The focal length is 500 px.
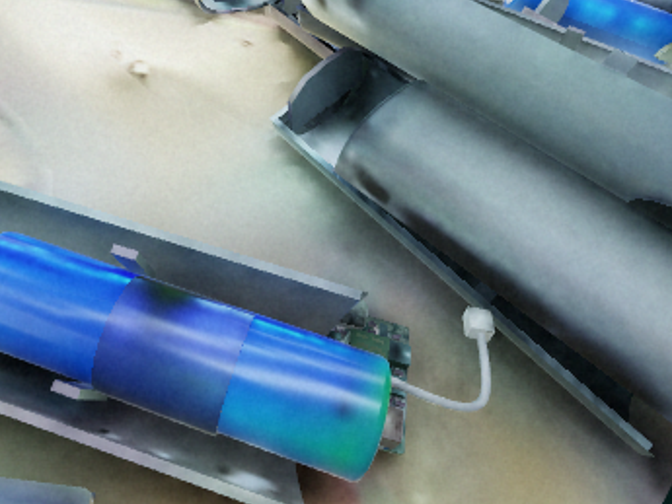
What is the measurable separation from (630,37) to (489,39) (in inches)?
5.55

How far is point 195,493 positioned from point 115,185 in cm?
6.8

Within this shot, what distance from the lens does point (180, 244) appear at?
7.8 centimetres

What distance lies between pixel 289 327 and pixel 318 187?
60 mm

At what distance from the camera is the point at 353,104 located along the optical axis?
14.1cm

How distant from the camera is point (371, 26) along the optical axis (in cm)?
10.4

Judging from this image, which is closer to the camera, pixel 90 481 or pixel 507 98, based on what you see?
pixel 90 481

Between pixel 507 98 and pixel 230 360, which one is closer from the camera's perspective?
pixel 230 360

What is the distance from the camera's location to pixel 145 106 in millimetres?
129

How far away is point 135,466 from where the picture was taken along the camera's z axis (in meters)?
0.079

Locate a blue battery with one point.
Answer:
(168, 325)

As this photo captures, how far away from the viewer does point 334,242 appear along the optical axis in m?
0.118

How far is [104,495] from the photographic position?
7.5 centimetres

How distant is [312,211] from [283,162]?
0.018 meters

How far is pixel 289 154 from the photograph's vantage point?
0.435 feet

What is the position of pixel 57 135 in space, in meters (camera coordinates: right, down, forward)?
(-0.070, -0.029, 0.114)

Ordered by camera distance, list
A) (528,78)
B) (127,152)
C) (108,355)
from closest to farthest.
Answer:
1. (108,355)
2. (528,78)
3. (127,152)

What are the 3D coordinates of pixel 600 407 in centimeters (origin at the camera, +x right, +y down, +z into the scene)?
(4.5, 2.7, 10.1)
